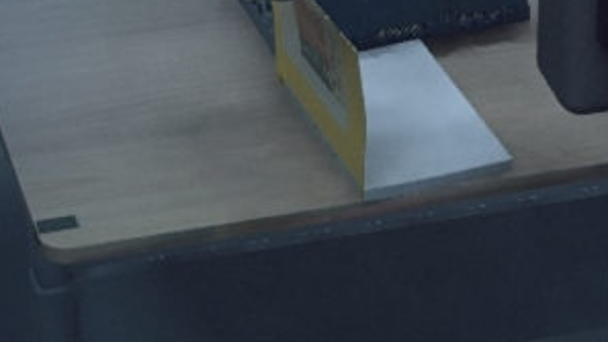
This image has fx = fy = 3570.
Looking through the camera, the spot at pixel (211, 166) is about 10.5 feet away.
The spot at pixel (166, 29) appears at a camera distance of 11.2 feet.
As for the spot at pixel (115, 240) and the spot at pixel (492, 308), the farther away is the spot at pixel (492, 308).
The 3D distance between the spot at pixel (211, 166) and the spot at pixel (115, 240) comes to 0.5 feet.
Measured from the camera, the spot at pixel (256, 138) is 10.7 feet away.
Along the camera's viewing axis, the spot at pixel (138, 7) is 11.3 feet out.
